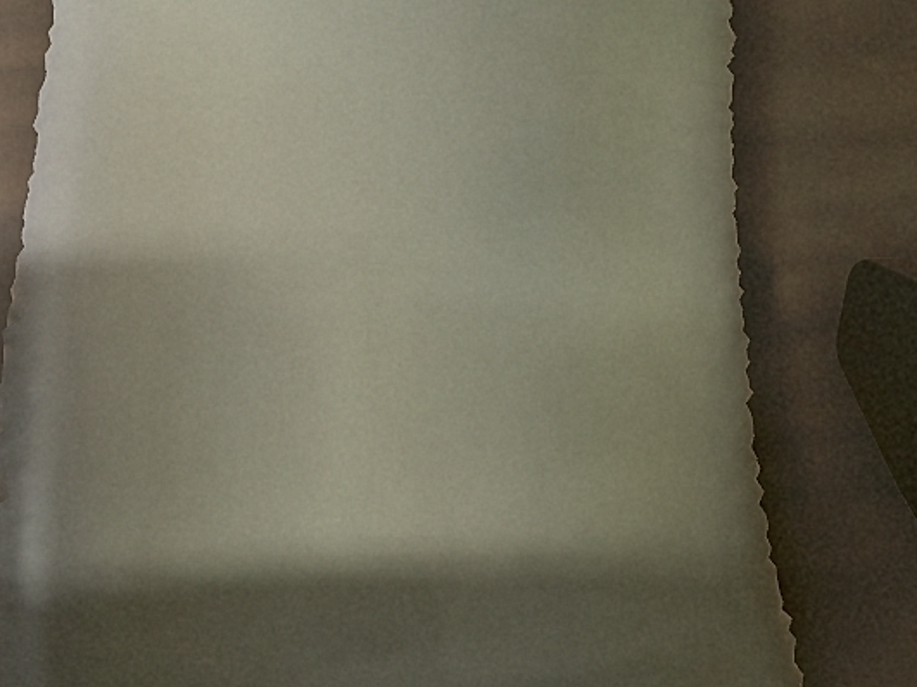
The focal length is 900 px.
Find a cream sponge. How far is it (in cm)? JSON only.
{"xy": [446, 296], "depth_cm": 8.7}
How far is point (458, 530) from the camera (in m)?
0.083
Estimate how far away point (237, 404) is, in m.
0.085
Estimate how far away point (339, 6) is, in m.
0.092
